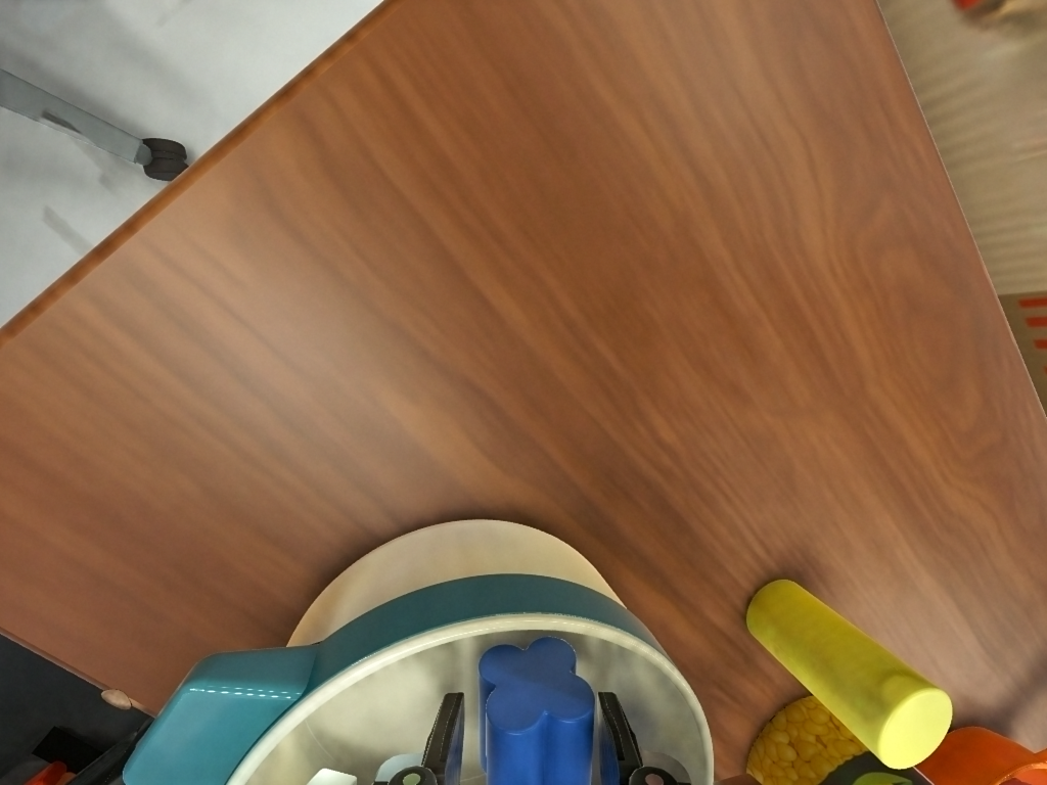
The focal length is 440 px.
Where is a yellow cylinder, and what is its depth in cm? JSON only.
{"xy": [899, 706], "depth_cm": 13.6}
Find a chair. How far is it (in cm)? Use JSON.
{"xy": [156, 157], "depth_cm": 66.7}
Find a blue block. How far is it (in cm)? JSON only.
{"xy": [541, 697], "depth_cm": 14.0}
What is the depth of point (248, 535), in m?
0.14
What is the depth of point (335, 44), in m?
0.12
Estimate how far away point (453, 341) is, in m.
0.14
